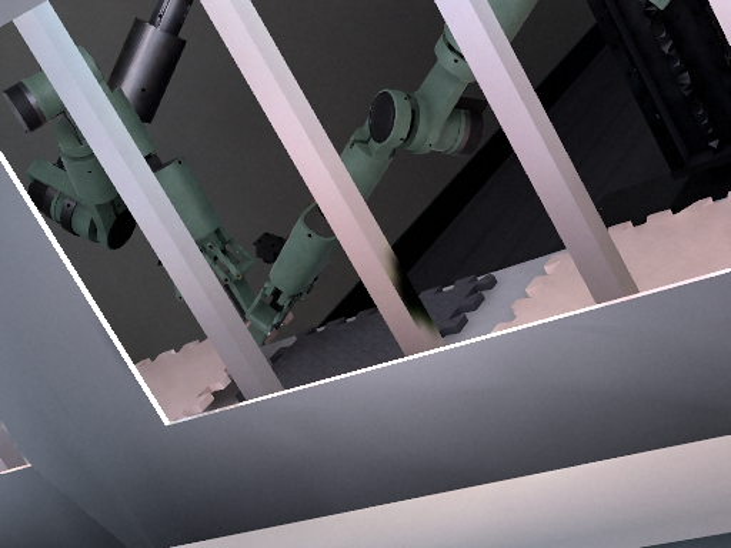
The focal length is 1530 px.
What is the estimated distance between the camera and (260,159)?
353.2cm

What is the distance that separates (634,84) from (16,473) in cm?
138.4

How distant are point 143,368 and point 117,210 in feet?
0.708

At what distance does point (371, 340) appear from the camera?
1635 mm

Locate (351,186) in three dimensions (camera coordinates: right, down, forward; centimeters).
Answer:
(-0.7, -4.8, 84.2)

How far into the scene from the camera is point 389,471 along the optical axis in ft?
2.129

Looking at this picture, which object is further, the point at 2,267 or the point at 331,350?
the point at 331,350

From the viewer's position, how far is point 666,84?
2.021 m

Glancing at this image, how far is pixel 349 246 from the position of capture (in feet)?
2.778

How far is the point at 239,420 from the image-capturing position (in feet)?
2.218

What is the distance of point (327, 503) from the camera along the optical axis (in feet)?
2.218

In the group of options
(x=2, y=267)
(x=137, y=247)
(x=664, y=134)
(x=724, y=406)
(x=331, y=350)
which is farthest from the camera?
(x=137, y=247)

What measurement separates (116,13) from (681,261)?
2141 millimetres

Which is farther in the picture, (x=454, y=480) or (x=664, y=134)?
(x=664, y=134)

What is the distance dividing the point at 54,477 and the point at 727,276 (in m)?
0.376

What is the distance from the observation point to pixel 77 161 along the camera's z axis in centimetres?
182.1

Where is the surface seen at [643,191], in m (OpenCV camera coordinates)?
(0.403, -0.119, 2.212)
